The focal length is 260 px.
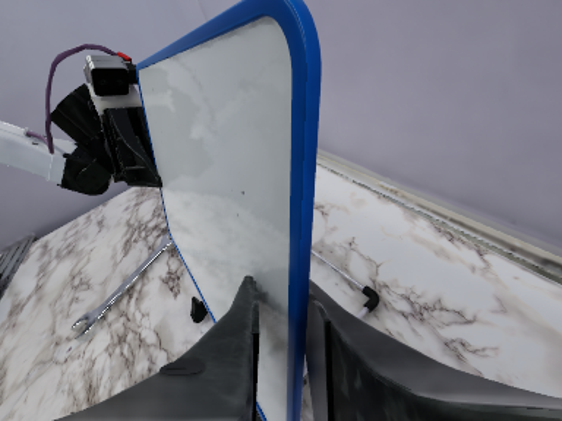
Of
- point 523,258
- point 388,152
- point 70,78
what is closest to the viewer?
point 523,258

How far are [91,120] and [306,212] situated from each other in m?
0.435

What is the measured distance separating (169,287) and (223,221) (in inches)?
12.31

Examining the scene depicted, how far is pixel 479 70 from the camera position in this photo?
242mm

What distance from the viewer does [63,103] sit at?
1.161 feet

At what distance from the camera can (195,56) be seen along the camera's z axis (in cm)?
12.0

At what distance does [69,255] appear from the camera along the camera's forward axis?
1.944ft

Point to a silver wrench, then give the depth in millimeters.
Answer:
(94,322), 381 millimeters

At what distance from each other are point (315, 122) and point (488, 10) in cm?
25.1

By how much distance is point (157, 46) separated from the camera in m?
0.730

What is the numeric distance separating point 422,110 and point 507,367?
25.6 cm

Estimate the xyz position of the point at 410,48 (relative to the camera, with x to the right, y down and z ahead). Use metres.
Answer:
(0.134, -0.169, 0.284)

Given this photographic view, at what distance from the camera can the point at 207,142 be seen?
0.135 m

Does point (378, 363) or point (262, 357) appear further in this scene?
point (262, 357)

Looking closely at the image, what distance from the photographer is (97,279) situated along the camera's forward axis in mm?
478

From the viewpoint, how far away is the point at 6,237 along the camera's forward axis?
2.409ft

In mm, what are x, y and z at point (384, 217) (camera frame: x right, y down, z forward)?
(138, 9, 364)

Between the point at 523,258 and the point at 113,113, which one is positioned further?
the point at 113,113
